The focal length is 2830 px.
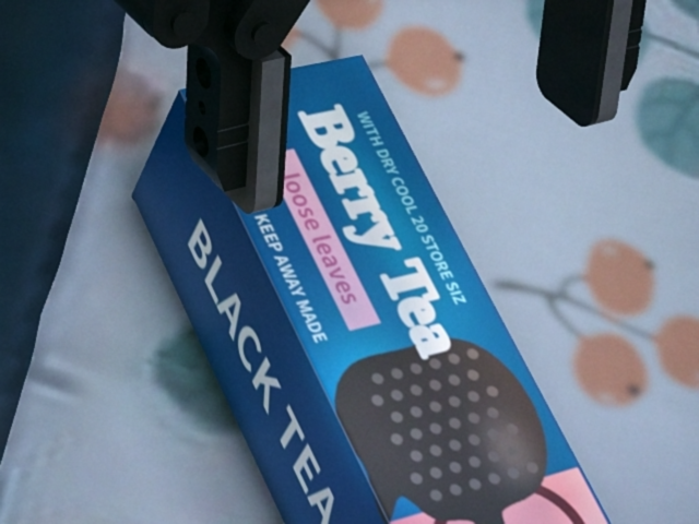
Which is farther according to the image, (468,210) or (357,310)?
(468,210)

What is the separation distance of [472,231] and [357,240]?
0.078m

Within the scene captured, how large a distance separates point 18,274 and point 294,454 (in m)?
0.083

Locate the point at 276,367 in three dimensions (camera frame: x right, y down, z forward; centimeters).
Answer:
(-1.6, 2.4, 63.8)

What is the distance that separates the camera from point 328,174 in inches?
25.74

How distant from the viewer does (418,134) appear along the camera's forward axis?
2.397 feet

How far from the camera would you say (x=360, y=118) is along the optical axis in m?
0.666

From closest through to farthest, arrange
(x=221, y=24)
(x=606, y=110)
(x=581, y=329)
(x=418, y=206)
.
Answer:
(x=221, y=24)
(x=606, y=110)
(x=418, y=206)
(x=581, y=329)

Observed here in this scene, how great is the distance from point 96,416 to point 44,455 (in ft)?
0.056

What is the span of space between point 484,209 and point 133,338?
0.107 m

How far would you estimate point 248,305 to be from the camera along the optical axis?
2.115 ft

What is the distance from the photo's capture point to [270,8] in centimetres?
54.9

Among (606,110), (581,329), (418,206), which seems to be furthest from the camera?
(581,329)

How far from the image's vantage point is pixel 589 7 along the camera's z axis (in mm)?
604

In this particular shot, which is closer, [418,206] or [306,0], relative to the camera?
[306,0]

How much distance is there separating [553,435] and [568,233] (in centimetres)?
10.6

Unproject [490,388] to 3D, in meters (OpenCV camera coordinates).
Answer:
(0.032, 0.028, 0.635)

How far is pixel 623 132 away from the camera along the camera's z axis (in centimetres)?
75.4

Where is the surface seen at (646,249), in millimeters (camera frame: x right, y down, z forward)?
(77, -3, 734)

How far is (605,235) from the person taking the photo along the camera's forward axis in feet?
2.402

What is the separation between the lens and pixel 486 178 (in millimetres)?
730

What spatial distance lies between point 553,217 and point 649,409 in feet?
0.192

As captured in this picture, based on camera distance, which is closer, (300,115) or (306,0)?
(306,0)
